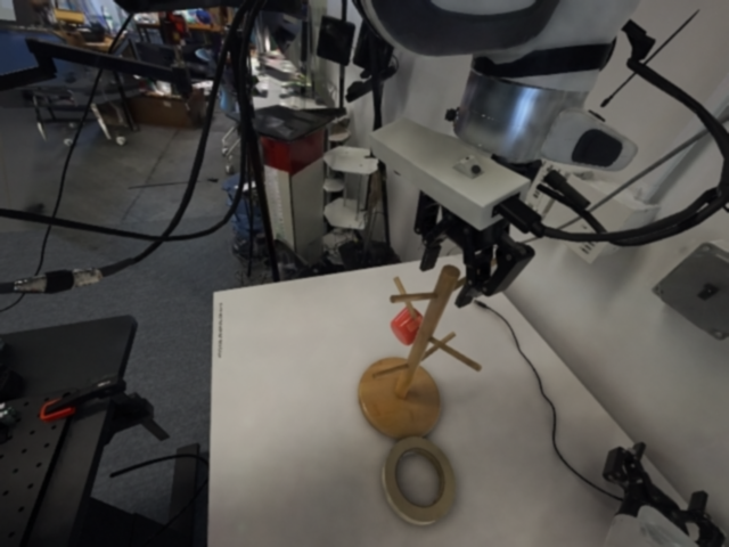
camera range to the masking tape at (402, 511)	444 mm
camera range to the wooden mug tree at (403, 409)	565 mm
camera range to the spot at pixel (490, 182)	183 mm
